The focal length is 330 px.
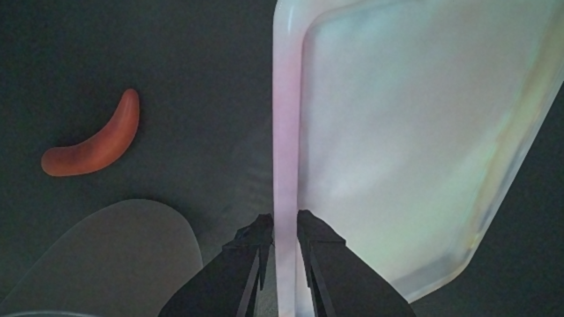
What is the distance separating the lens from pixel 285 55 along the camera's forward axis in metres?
0.10

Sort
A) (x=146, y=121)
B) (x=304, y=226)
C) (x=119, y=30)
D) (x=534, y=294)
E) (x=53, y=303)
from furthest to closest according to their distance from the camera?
1. (x=534, y=294)
2. (x=146, y=121)
3. (x=119, y=30)
4. (x=53, y=303)
5. (x=304, y=226)

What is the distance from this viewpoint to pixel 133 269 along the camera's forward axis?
0.636ft

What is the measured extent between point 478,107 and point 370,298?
4.77 inches

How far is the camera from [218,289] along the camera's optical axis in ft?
0.31

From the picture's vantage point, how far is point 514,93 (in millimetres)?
166

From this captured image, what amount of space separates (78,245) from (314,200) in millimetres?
151

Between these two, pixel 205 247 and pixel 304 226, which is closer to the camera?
pixel 304 226

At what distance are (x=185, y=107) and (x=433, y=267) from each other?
20.7cm

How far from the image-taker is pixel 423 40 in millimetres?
126

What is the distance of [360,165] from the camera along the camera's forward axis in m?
0.15

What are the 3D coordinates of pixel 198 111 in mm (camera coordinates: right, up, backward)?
(-56, 32, -222)

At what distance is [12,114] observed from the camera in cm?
22.4

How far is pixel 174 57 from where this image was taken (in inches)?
7.94

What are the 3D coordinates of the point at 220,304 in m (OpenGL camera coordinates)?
(-0.016, -0.039, -0.087)

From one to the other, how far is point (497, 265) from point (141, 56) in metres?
0.35

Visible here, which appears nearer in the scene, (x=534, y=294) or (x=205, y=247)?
(x=205, y=247)

